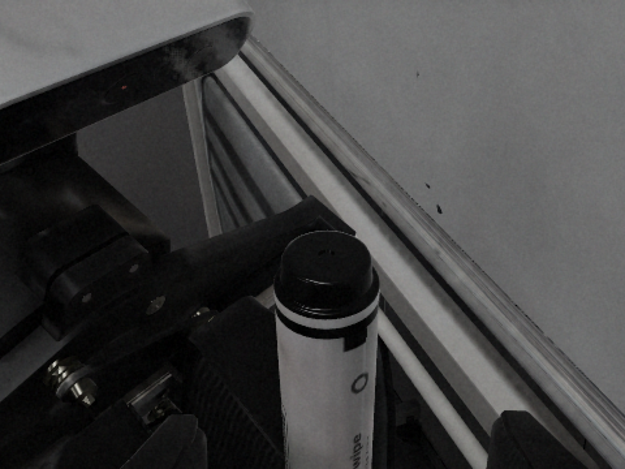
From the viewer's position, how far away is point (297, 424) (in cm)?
12.0

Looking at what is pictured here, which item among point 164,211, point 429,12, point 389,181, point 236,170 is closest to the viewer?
point 429,12

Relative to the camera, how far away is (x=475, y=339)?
345 mm

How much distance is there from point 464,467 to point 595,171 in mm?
938

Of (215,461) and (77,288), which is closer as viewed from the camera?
(77,288)

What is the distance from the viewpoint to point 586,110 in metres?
0.212

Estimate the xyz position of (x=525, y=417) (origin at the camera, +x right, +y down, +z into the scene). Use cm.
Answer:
(3.2, 2.8, 11.5)

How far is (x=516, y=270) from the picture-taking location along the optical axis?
274 millimetres

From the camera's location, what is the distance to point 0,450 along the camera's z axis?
166 millimetres

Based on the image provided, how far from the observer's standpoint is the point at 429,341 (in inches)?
14.12

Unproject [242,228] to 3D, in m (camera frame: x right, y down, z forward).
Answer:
(-0.019, -0.002, 0.206)

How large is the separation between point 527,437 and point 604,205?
0.414 feet

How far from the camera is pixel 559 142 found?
8.99 inches

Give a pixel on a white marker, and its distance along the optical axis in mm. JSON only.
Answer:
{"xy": [332, 362], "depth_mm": 109}

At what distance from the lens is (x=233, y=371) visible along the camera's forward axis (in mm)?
170

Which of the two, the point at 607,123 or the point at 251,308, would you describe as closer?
the point at 251,308

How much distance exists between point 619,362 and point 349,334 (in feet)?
0.500

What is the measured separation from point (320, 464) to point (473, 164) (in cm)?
18.2
